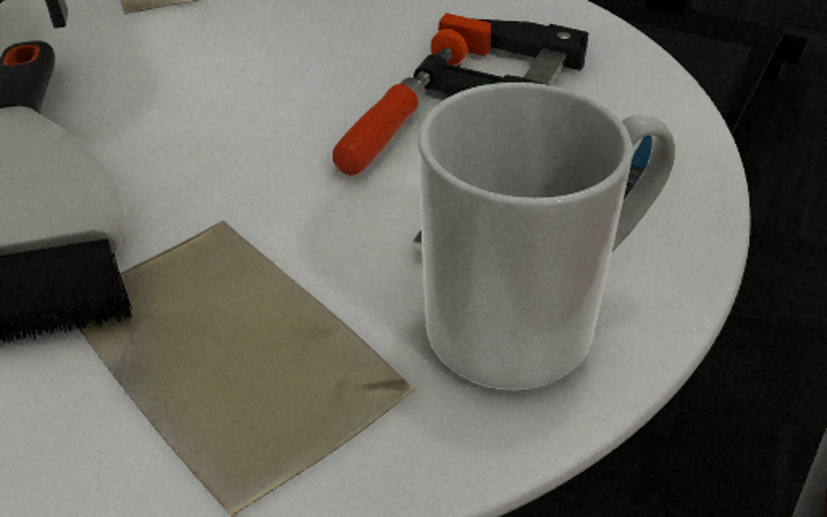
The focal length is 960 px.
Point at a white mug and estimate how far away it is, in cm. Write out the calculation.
Pixel: (537, 172)
Opposite edges: (472, 381), (564, 88)
Size in the image = sqrt((564 - 472)**2 + (381 - 88)**2) = 307 px
Actual size ~ 14.3 cm
Distance from the camera = focal length * actual size / size in the image = 960 * 14.3 / 307 = 44.7 cm
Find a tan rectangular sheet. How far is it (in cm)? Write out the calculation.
Pixel: (264, 361)
Opposite edges: (153, 426), (311, 294)
Size in the image = sqrt((311 - 153)**2 + (426 - 294)**2) = 206 px
Actual size ~ 10.9 cm
Distance from the camera = focal length * actual size / size in the image = 960 * 10.9 / 206 = 50.8 cm
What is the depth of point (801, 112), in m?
1.95
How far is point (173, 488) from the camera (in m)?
0.43
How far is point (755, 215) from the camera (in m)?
1.71
